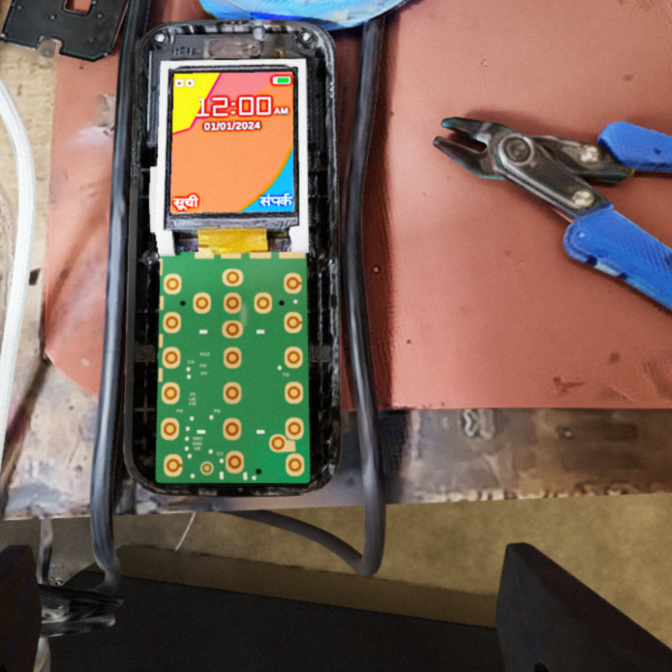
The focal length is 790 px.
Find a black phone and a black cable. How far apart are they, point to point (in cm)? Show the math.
Black phone: pixel (273, 351), depth ≈ 17.8 cm
Black cable: pixel (367, 380), depth ≈ 18.3 cm
Gap across the image ≈ 2.3 cm
Depth gap = 18.3 - 17.8 = 0.5 cm
Distance = sqrt(gap across the image^2 + depth gap^2) = sqrt(2.3^2 + 0.5^2) = 2.4 cm
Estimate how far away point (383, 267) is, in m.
0.19
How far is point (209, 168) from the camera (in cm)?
18.3
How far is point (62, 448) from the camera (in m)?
0.19
